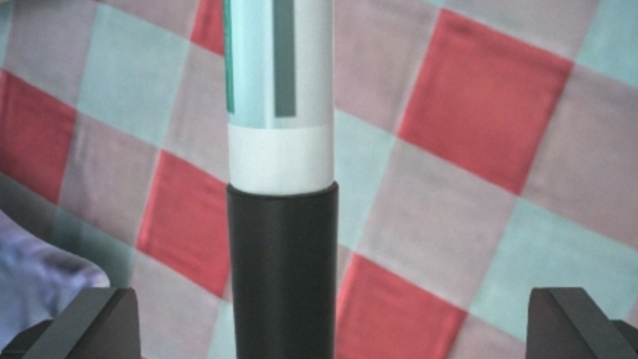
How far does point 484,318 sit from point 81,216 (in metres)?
0.160

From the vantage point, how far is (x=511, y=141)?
23.9cm

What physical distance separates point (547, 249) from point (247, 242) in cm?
14.5

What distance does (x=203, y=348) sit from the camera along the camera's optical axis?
1.014 ft

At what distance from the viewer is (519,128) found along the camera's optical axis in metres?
0.237

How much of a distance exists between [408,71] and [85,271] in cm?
13.2

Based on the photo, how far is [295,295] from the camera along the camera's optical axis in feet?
0.384

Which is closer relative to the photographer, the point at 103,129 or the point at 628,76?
the point at 628,76

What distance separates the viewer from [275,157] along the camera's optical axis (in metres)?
0.113

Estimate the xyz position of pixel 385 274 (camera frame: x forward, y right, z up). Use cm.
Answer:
(26.7, 2.1, -3.0)

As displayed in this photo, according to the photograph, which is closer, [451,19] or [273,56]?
[273,56]

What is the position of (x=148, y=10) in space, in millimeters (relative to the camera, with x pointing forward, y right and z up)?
(291, -58, 58)

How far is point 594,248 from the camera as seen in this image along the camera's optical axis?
0.233 m

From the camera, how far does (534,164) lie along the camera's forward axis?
23.7 centimetres

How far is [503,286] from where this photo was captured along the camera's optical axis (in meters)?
0.249

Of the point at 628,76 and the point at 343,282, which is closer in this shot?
the point at 628,76

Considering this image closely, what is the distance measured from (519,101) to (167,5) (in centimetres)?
12.4

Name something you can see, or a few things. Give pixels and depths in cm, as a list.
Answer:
- teal marker [272,104]: 11.1 cm
- black marker cap [275,352]: 11.9 cm
